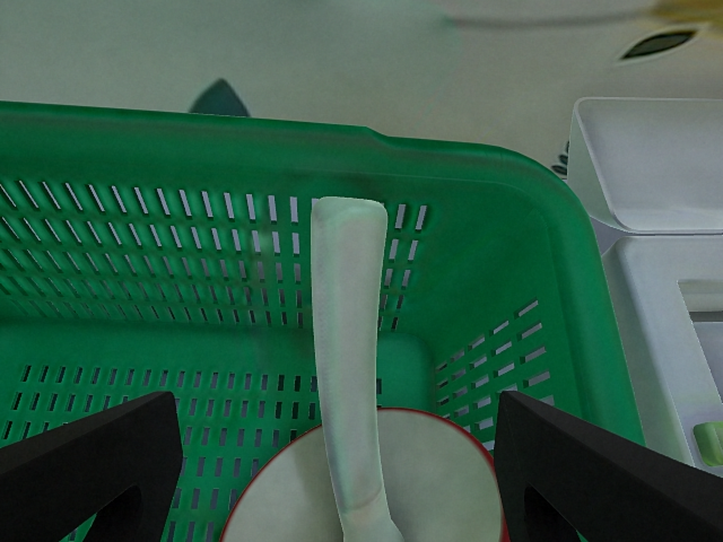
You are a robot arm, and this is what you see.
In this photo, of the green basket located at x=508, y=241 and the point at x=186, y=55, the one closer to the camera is the green basket located at x=508, y=241.
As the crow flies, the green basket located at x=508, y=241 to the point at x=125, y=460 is 5 inches.
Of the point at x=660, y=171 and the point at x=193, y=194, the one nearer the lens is the point at x=193, y=194.
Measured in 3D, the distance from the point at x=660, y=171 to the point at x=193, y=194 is 8 inches.
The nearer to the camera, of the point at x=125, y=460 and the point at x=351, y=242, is the point at x=125, y=460.
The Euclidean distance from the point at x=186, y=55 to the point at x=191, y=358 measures 5 inches.
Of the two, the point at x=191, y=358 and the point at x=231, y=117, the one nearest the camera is the point at x=231, y=117.
